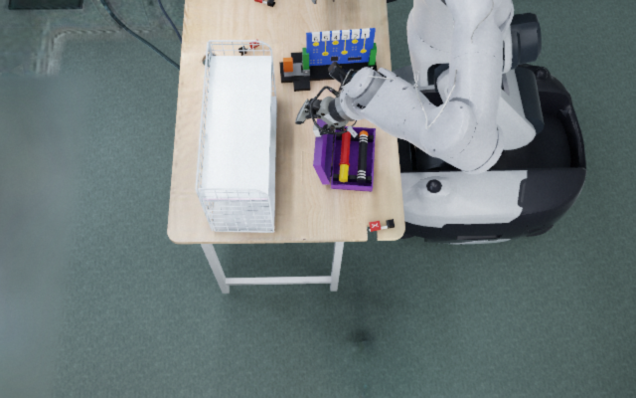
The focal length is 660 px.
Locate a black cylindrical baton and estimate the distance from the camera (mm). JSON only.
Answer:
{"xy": [363, 157], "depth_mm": 1706}

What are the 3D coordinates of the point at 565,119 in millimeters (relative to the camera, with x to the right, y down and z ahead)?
(857, -273, 2266)

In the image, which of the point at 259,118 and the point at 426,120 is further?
the point at 259,118

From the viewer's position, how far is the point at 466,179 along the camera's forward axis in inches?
81.20

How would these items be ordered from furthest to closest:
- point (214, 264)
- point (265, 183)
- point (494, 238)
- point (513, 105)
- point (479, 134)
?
point (494, 238)
point (214, 264)
point (513, 105)
point (265, 183)
point (479, 134)

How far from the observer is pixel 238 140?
1.531m

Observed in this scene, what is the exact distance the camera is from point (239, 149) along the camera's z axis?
1.521 metres

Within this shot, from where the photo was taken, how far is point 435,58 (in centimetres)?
161.0

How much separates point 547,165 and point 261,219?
113.7cm

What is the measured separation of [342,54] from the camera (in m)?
1.785

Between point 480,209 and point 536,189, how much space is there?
0.623 ft

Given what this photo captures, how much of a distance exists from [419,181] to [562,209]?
0.470 m

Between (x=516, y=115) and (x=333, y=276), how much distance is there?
0.751 metres

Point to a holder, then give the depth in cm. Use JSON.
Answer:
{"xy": [289, 71], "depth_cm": 182.9}

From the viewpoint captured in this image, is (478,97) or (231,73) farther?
(231,73)

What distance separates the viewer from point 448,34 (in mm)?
1523

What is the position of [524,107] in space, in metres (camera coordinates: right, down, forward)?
(0.604, -0.266, 1.921)

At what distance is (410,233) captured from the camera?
218.3 cm

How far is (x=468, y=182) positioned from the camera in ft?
6.760
